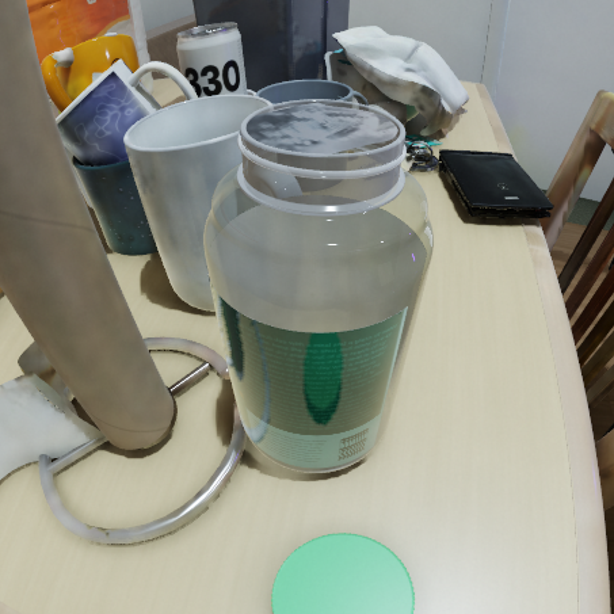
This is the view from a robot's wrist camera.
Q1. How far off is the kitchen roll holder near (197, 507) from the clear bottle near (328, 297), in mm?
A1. 134 mm.

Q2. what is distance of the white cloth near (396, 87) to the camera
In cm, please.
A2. 42.5 cm.

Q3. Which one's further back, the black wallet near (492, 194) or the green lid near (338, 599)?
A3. The black wallet.

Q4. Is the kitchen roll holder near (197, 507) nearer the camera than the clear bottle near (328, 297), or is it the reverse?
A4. The clear bottle.

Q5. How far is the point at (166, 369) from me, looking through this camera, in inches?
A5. 10.4 in.

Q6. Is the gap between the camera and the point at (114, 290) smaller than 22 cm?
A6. Yes.

